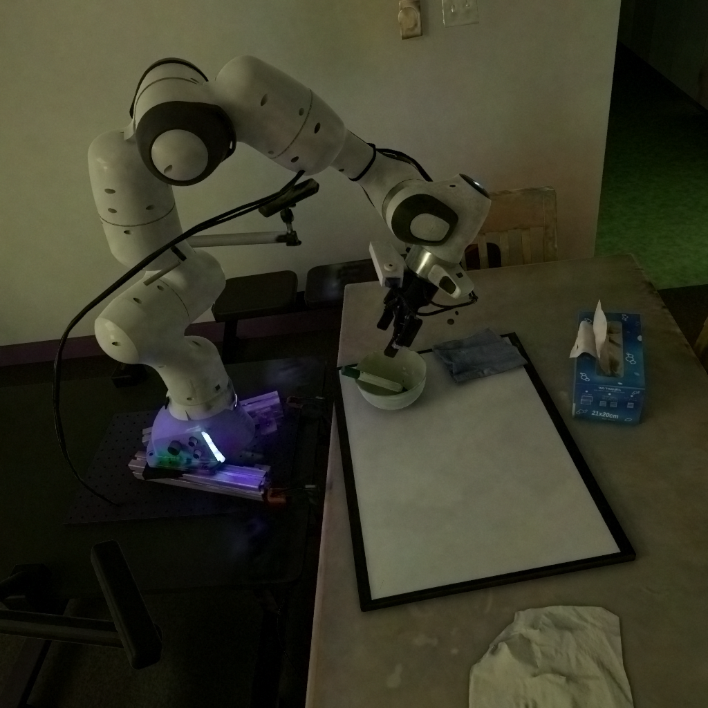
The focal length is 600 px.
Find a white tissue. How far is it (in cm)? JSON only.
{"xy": [593, 339], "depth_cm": 118.8}
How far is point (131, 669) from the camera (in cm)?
171.4
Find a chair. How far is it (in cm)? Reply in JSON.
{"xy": [534, 202], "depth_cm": 162.8}
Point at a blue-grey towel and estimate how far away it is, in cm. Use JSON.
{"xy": [481, 347], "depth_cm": 133.0}
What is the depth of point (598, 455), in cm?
109.8
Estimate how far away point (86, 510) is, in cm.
121.2
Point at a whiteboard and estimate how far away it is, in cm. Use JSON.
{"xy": [461, 475], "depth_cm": 109.7}
